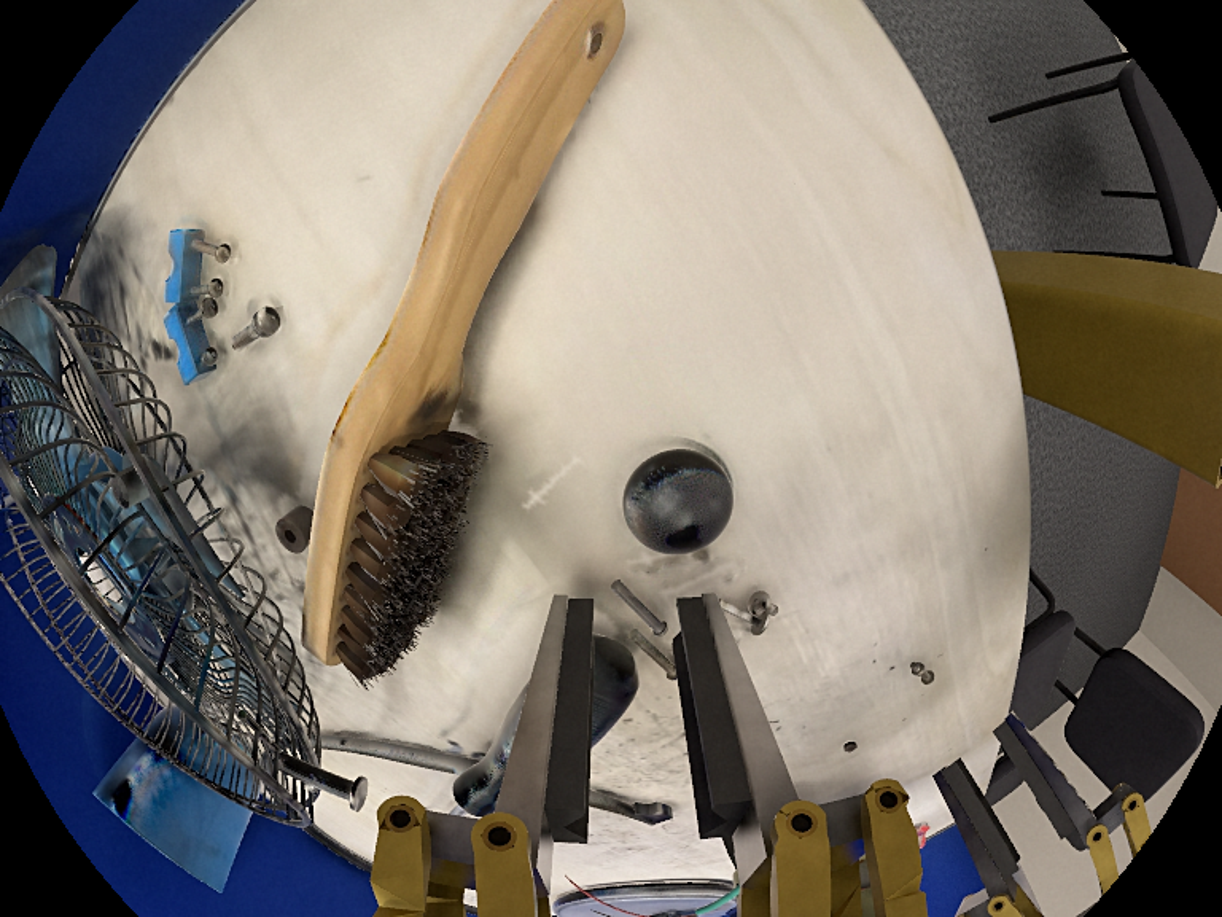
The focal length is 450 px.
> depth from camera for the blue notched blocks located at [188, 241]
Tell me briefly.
Roughly 93 mm from the viewpoint.
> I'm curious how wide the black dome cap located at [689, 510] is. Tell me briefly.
About 32 mm across.
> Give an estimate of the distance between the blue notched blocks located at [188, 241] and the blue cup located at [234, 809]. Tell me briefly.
Best guess: 347 mm.
